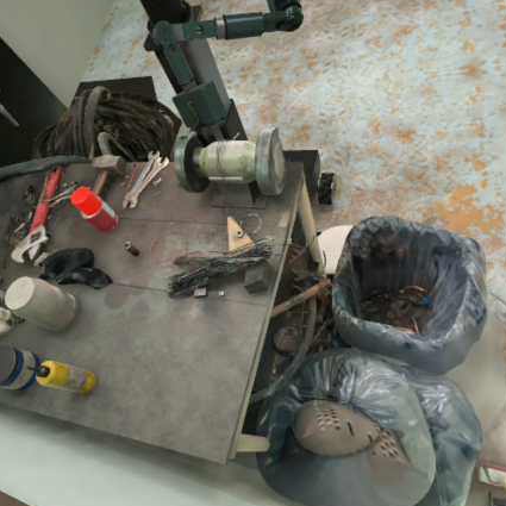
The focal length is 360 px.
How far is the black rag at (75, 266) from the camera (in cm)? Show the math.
Actual span: about 10.3 cm
Opposite edges: (74, 283), (78, 247)
Span in pixels = sqrt((78 - 74)^2 + (283 - 247)^2) = 36 px
Distance from the camera = focal length * actual span / span in pixels = 360 * 10.3 / 36 = 103.0 cm
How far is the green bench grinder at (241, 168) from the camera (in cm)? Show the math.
Actual span: about 26.5 cm
Opposite edges: (176, 172), (287, 166)
Span in pixels = sqrt((287 - 176)^2 + (172 - 166)^2) = 111 px
Distance from the camera = focal length * actual span / span in pixels = 360 * 26.5 / 111 = 85.9 cm
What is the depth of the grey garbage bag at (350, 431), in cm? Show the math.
Actual span: about 62.6 cm
Opposite edges: (259, 409), (474, 463)
Span in pixels = sqrt((474 - 259)^2 + (463 - 409)^2) = 222 px
Distance from the camera = focal length * actual span / span in pixels = 360 * 62.6 / 222 = 101.5 cm
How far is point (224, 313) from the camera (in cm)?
84.2
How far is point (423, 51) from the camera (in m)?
2.21
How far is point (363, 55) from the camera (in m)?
2.34
